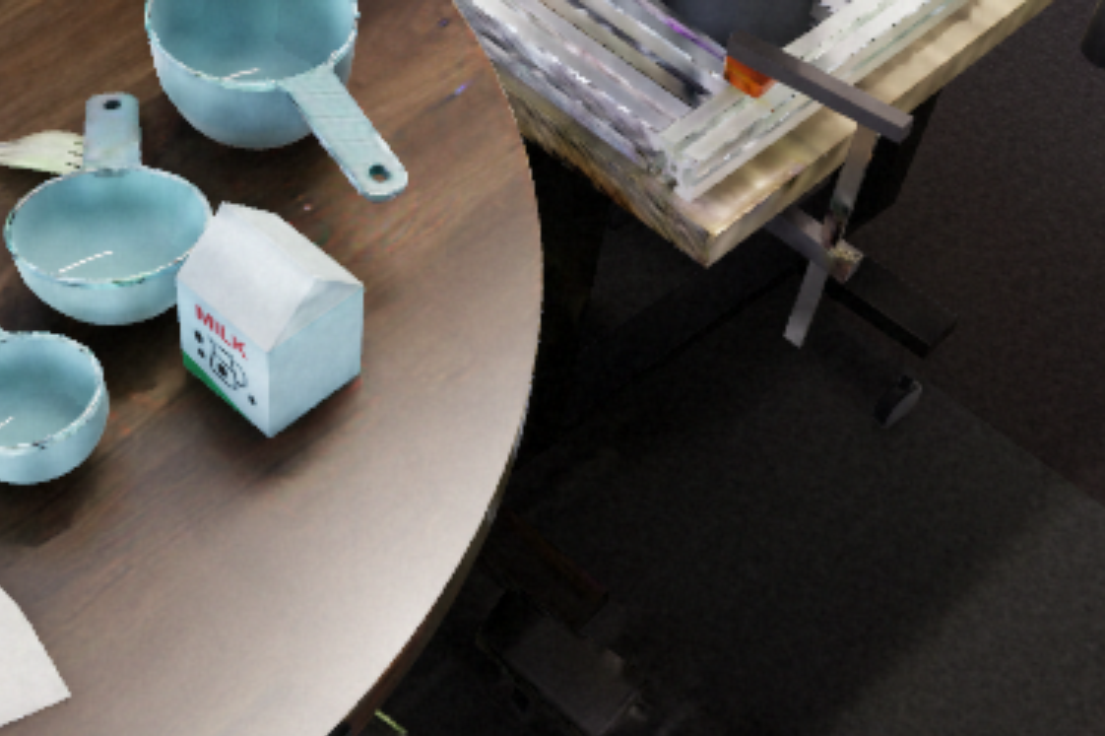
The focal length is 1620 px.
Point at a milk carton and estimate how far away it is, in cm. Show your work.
Position in the image: (293, 344)
Opposite edges: (187, 257), (345, 383)
Span in the image = √((345 − 187)² + (383 − 257)²) = 202 px
Physical span ≈ 8.3 cm
Distance from the camera = focal length × physical span ÷ span in the image = 1620 × 8.3 ÷ 202 = 66.6 cm
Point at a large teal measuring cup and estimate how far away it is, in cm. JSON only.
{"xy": [255, 75], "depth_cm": 75.7}
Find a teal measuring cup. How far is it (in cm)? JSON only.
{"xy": [63, 243], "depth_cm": 67.9}
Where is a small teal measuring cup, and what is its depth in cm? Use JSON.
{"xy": [57, 421], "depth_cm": 63.4}
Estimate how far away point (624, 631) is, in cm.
187.0
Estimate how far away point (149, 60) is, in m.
0.761
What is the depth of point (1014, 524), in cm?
201.5
